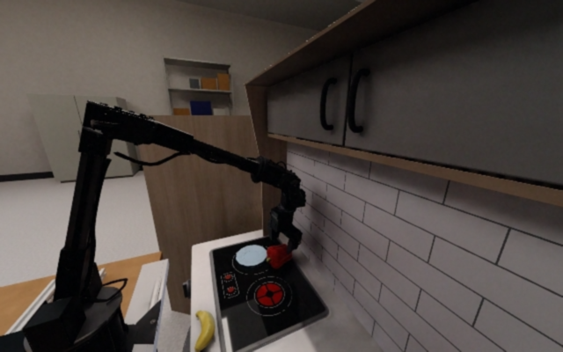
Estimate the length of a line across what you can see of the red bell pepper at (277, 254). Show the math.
Actual size ≈ 4.9 cm
Opposite edges: (271, 246), (284, 263)
Size in pixels = √((284 - 271)² + (263 - 246)²) = 21 px
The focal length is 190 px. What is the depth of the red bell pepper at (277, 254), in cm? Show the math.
Depth = focal length × actual size / size in pixels = 190 × 4.9 / 21 = 44.3 cm
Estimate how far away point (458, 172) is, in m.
0.143
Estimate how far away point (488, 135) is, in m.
0.127
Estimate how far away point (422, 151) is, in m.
0.165
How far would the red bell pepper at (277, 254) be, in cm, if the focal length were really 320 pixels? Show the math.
Depth = focal length × actual size / size in pixels = 320 × 4.9 / 21 = 74.7 cm
